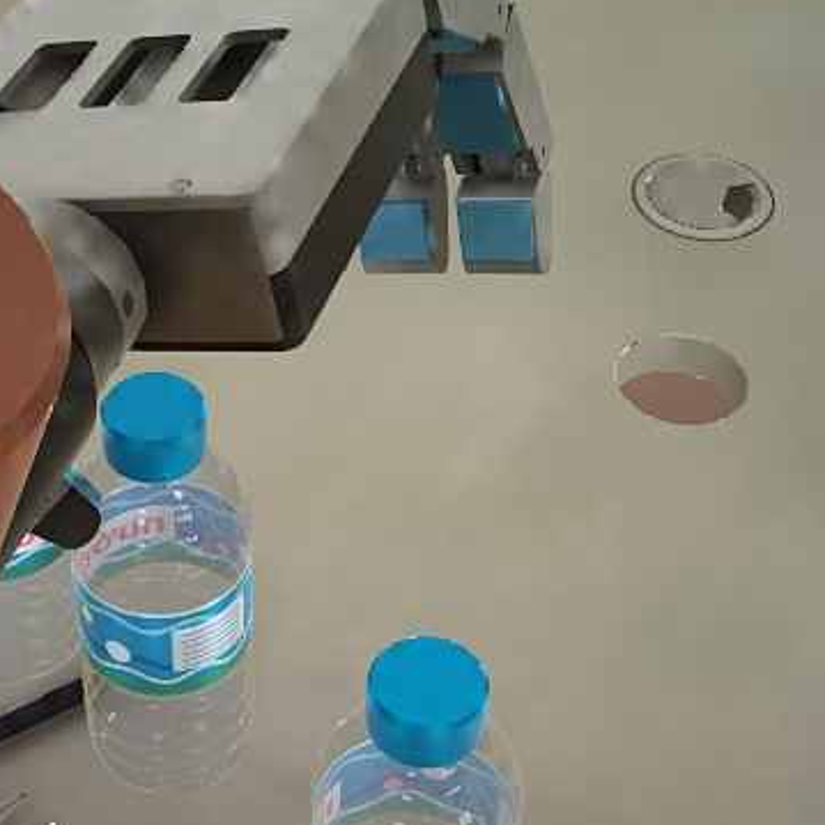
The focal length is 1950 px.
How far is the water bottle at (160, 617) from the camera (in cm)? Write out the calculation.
Actual size: about 5.5 cm
Edge pixels: (78, 618), (252, 616)
Apparent size = sqrt((252 - 78)^2 + (618 - 616)^2) = 174 px
Distance from the camera = focal length * actual size / apparent size = 1950 * 5.5 / 174 = 61.6 cm
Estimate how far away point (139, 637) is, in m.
0.601
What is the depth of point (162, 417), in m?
0.564
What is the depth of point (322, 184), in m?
0.406
